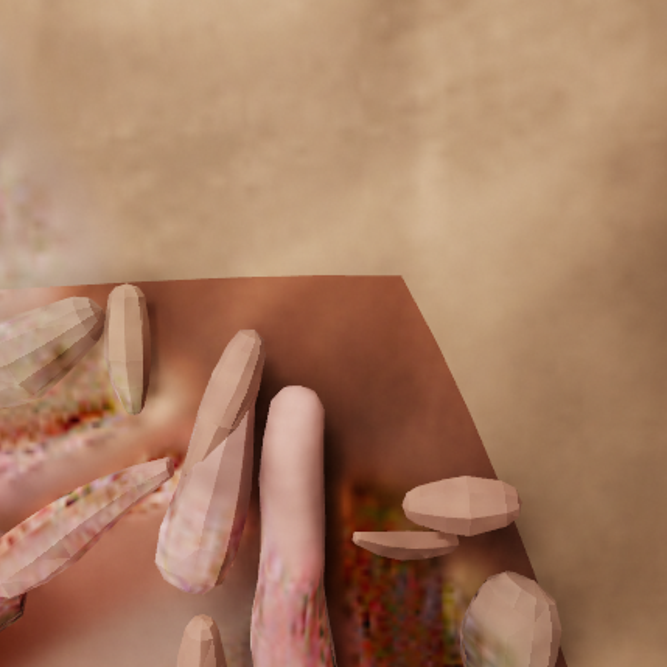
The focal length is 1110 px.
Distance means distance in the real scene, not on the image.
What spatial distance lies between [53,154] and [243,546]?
74 millimetres

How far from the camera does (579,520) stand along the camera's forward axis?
19.4 centimetres

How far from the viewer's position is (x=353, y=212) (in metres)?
0.180

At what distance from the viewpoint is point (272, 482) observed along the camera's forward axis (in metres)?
0.178

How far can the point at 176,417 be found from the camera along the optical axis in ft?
0.614

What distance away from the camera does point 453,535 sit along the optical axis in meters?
0.184

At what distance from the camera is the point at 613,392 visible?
18.8 cm

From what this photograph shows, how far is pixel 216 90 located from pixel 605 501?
0.096m

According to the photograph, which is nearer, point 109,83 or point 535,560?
point 109,83

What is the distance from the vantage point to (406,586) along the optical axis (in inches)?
7.70

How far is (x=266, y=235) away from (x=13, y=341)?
44 mm

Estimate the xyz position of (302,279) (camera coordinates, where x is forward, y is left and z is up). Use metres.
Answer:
(0.182, 0.005, 0.009)

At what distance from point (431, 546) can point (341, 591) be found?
0.024 m

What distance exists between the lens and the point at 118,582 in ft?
0.637

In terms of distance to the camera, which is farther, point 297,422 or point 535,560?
point 535,560

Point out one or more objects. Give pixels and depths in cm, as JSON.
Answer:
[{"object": "root", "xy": [302, 621], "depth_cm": 18.3}]

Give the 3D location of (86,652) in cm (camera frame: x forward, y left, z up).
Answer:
(19.7, 4.4, -5.7)
